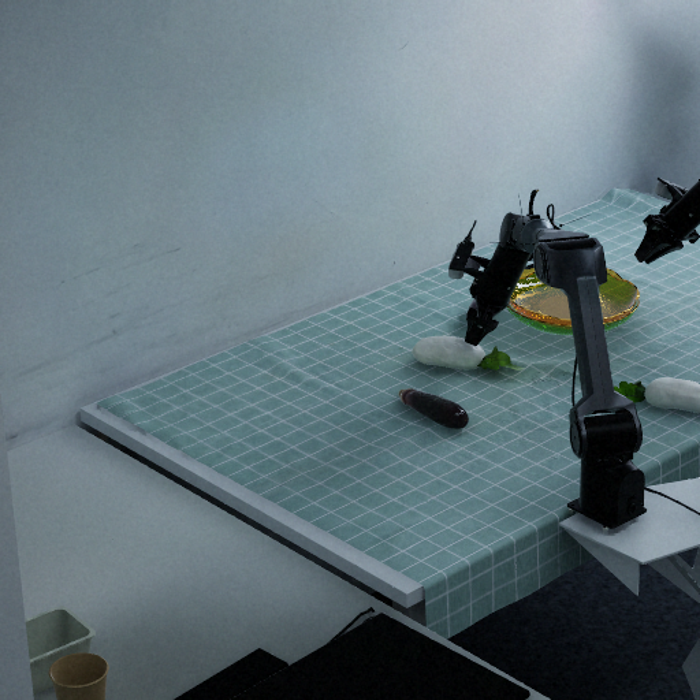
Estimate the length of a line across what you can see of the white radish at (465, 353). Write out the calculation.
True size ≈ 17.2 cm
Edges: (414, 346), (511, 360)
Size in the image = √((511 − 414)² + (360 − 346)²) = 98 px
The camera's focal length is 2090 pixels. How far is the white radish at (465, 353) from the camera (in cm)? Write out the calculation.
Distance from the camera = focal length × true size ÷ size in the image = 2090 × 17.2 ÷ 98 = 366.8 cm
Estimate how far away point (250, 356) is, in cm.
366.1
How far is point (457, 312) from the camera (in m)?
3.804
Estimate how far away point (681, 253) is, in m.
4.023
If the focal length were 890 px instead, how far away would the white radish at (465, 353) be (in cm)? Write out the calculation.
Distance from the camera = focal length × true size ÷ size in the image = 890 × 17.2 ÷ 98 = 156.2 cm
